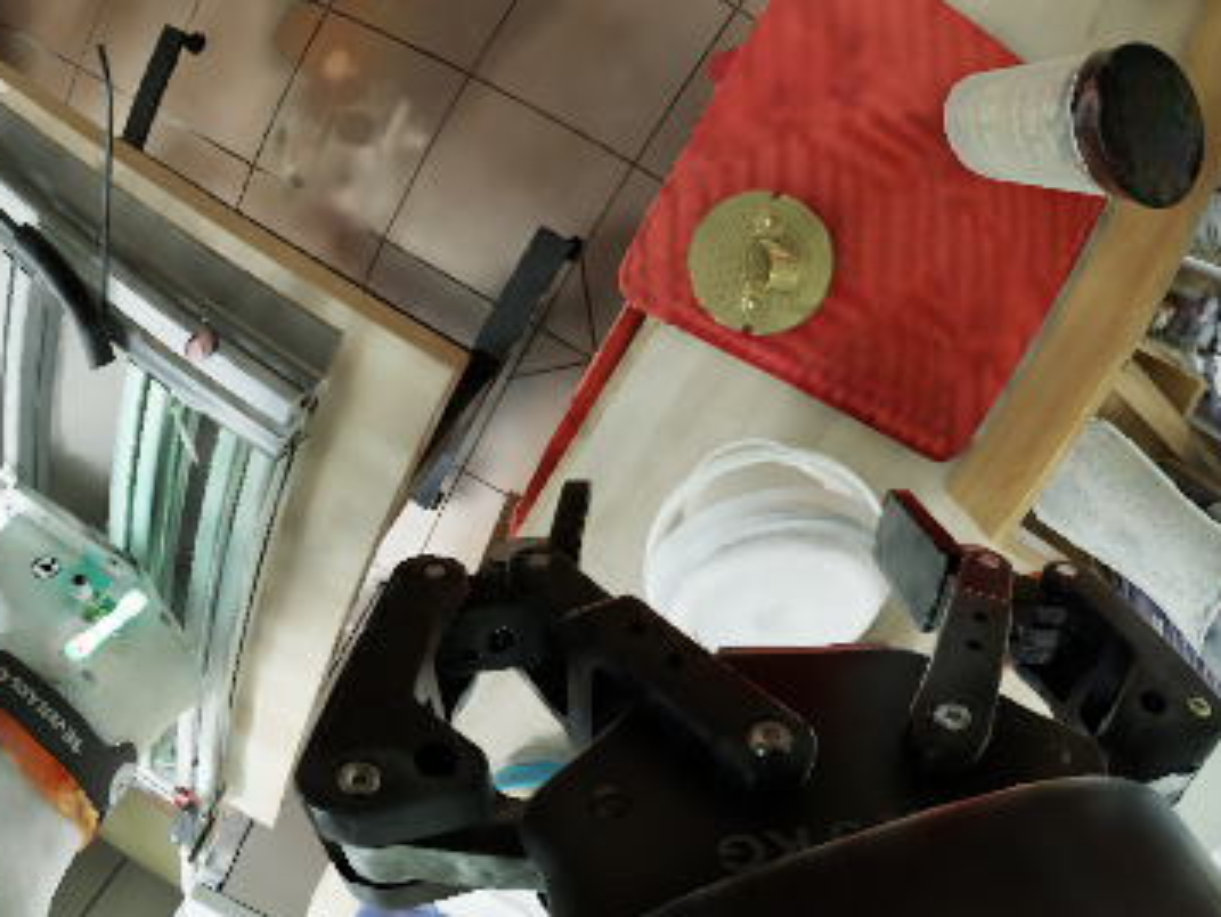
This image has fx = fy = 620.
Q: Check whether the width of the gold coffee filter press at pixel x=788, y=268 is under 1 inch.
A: No.
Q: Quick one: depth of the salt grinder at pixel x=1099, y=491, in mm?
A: 230 millimetres.
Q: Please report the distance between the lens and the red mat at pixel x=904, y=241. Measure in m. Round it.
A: 0.24 metres.
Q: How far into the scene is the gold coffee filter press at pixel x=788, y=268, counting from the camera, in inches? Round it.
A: 8 inches.
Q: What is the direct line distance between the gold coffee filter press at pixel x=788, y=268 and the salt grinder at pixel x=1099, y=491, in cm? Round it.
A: 18 centimetres.
